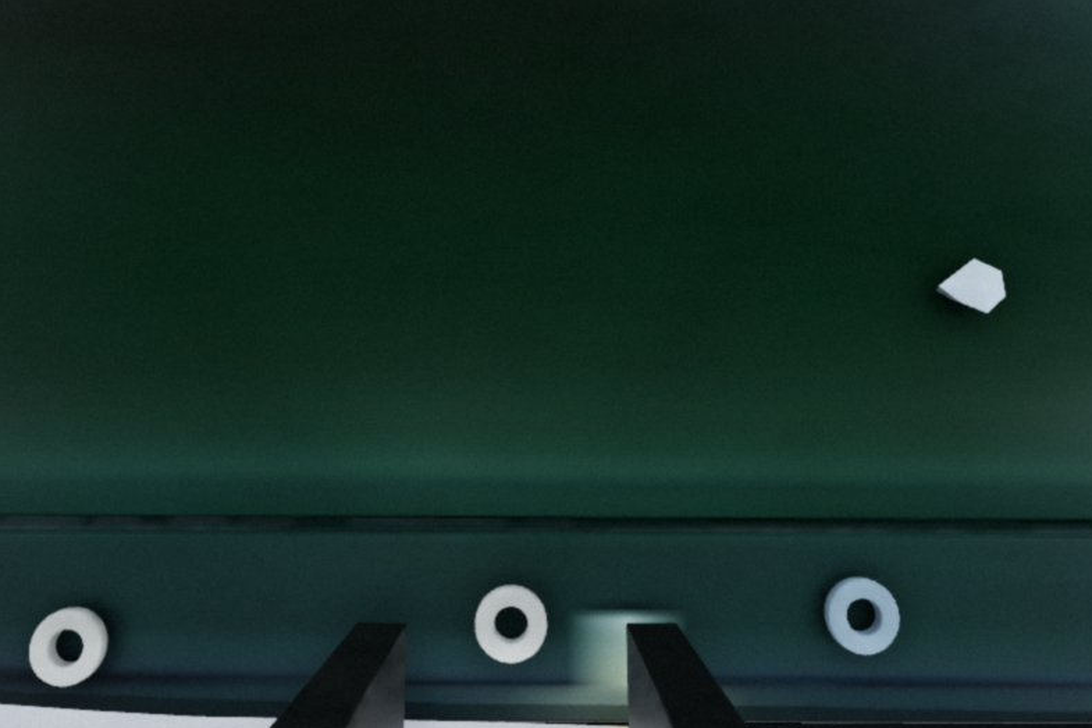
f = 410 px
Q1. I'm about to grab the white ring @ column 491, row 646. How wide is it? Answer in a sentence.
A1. A gripper closing on the white ring @ column 491, row 646 needs an opening of about 1.4 centimeters.

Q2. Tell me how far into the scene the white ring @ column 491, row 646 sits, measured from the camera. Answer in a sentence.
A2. The distance between the lens and the white ring @ column 491, row 646 is 8.0 centimeters.

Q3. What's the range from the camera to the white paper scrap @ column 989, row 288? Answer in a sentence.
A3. The white paper scrap @ column 989, row 288 appears at a camera distance of 9.3 centimeters.

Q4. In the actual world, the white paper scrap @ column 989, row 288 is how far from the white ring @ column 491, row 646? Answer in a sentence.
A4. A string stretched from the white paper scrap @ column 989, row 288 to the white ring @ column 491, row 646 would measure 13.1 centimeters.

